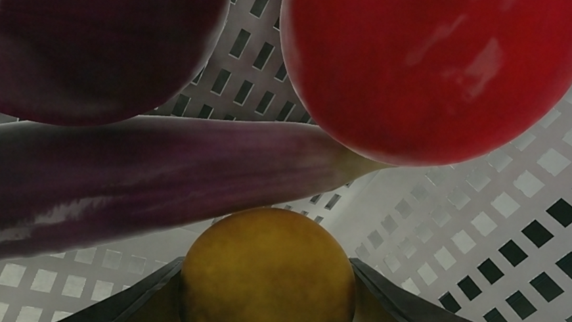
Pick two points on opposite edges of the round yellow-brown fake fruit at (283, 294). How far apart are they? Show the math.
Physical size ≈ 5.6 cm
Edges: (177, 294), (356, 294)
Apparent size = 356 - 177 = 179 px
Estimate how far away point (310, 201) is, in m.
0.184
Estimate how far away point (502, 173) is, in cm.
13.4
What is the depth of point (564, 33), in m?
0.065
